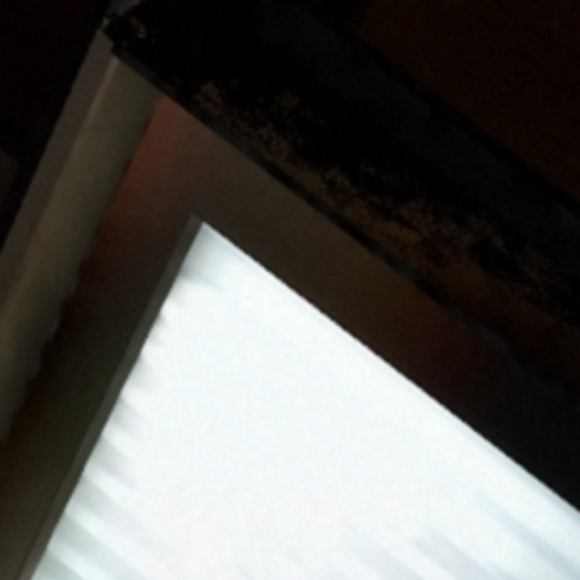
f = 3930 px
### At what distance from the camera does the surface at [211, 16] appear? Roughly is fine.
3.3 m.

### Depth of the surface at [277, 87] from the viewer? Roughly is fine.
3.3 m.

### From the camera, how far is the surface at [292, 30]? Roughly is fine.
3.3 m.

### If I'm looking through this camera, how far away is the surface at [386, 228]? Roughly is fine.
3.2 m.

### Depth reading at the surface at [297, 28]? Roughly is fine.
3.3 m.

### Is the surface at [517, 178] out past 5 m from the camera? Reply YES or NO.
NO.

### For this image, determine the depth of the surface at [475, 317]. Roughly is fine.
3.2 m.

